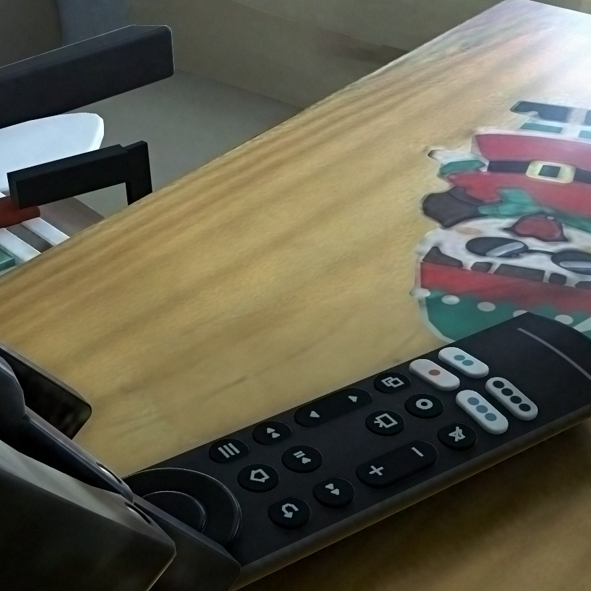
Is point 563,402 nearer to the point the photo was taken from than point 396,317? yes
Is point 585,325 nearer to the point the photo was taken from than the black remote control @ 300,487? no
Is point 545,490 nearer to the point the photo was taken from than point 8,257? yes
